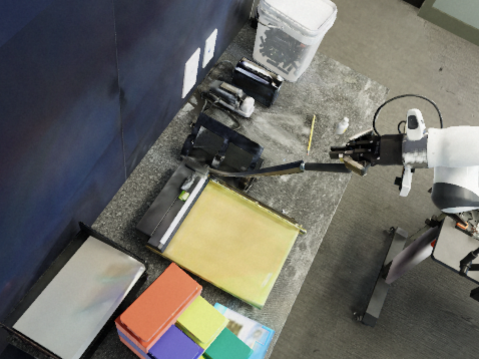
Q: how long is the red giant brick at <165, 292> actually, not in the image
A: It comes to about 0.195 m.
Q: Any idea how wide the red giant brick at <165, 292> is?
A: 0.106 m, roughly.
Q: The red giant brick at <165, 292> and the yellow paper cutter at <227, 218>: distance?
A: About 0.380 m, straight-line.
